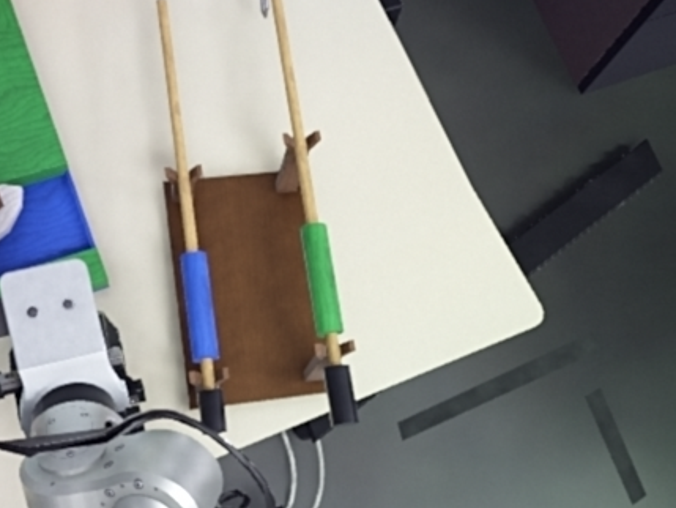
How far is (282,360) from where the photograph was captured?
0.779 meters

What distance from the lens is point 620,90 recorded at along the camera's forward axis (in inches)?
72.36

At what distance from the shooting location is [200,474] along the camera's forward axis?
1.676ft

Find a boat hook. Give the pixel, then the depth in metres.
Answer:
(193, 291), 0.729 metres

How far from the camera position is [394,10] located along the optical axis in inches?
36.61

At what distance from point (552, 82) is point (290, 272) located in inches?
45.09

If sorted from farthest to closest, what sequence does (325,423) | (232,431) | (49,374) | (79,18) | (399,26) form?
1. (399,26)
2. (325,423)
3. (79,18)
4. (232,431)
5. (49,374)

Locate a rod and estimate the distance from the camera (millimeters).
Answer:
(326, 281), 700 millimeters

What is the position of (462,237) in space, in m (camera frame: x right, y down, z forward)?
(0.103, -0.014, 0.841)

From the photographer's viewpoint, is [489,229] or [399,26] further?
[399,26]

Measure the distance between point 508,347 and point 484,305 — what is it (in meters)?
0.850

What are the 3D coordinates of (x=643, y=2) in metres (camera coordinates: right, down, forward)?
(0.466, -0.383, 1.569)

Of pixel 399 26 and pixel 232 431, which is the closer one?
pixel 232 431

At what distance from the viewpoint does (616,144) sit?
1803mm

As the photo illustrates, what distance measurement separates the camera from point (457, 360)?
5.360 ft

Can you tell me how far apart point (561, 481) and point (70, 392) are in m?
1.180

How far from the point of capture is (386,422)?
1.584 meters

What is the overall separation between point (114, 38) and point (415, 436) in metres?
0.926

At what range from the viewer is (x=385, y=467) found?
1.562 metres
